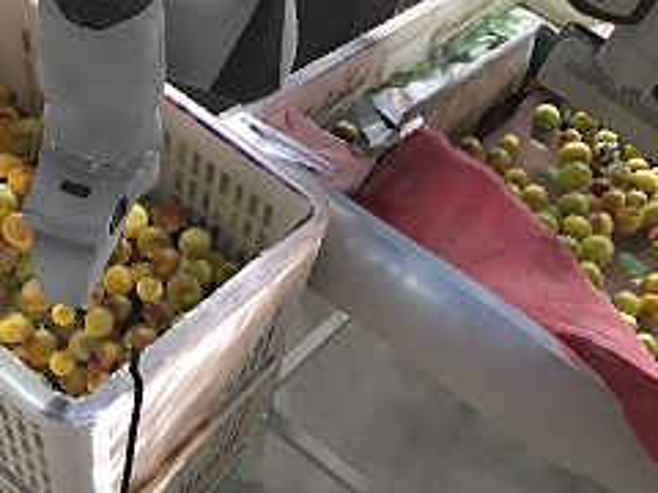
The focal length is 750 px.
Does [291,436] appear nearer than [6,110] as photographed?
No

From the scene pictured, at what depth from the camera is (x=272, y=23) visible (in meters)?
0.597

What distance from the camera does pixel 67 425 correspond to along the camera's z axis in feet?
1.895

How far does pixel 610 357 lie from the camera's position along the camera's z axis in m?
0.681

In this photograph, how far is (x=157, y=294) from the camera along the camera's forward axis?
33.24 inches

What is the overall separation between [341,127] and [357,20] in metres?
0.441

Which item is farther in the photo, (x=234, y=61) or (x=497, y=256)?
(x=497, y=256)

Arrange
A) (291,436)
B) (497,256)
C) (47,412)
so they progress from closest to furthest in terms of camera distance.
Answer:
(47,412) < (497,256) < (291,436)

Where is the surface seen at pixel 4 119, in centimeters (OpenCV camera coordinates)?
(-37.7, -14.2, 92.4)

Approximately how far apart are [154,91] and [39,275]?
6.95 inches

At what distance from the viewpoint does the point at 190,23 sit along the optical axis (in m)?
0.595

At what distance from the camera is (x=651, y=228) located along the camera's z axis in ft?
3.284

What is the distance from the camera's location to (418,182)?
92.1 cm

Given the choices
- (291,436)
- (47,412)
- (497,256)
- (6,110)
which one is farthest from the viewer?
(291,436)

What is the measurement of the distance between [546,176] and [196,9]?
0.627 meters

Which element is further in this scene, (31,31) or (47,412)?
(31,31)

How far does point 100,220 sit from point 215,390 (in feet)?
1.041

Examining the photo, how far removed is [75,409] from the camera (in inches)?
22.78

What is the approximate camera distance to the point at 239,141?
814 mm

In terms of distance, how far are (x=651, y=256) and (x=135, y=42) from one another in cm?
72.6

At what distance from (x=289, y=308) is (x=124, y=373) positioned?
11.67 inches

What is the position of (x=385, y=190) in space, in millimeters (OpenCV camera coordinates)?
(69, -63, 916)

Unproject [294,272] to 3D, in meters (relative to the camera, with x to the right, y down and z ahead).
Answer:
(-0.036, 0.032, 0.818)
